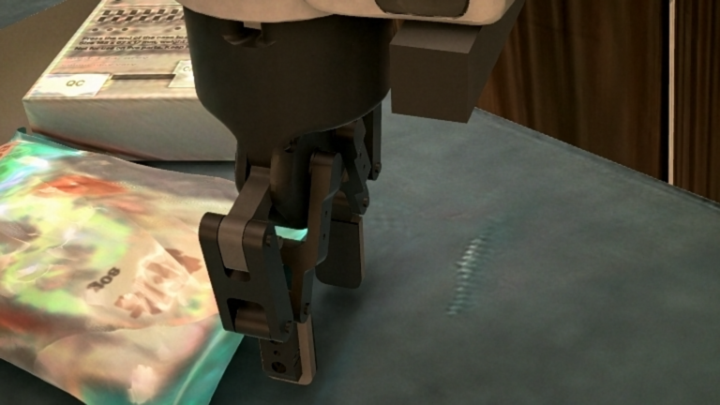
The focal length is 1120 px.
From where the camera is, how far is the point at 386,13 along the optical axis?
354 millimetres

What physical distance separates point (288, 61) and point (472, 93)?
2.52 inches

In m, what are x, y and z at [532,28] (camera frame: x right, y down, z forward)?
(0.166, -0.168, 1.078)

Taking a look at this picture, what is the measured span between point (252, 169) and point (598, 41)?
71.5 cm

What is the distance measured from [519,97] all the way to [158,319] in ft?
2.390

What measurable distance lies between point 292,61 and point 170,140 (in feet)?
0.864

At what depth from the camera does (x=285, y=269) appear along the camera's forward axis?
0.546 metres

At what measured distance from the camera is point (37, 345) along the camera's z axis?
18.85 inches

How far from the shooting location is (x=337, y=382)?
478 mm

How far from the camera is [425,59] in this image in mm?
345

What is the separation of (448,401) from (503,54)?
0.718m

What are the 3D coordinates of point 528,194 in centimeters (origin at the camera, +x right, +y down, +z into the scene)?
(8.6, -0.4, 57.4)

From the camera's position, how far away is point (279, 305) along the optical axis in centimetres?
40.8

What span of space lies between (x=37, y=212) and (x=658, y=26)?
0.682 meters

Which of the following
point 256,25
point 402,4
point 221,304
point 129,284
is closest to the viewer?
point 402,4

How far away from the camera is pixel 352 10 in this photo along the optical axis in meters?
0.354

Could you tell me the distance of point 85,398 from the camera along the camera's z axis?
462 mm

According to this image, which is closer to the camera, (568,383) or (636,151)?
(568,383)

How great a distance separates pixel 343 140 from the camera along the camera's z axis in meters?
0.440

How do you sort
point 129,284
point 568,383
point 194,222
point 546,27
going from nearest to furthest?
1. point 568,383
2. point 129,284
3. point 194,222
4. point 546,27

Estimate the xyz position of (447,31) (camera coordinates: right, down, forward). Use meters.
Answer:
(0.028, -0.054, 0.351)

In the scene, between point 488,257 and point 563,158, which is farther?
point 563,158

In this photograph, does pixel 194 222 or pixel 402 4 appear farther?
pixel 194 222
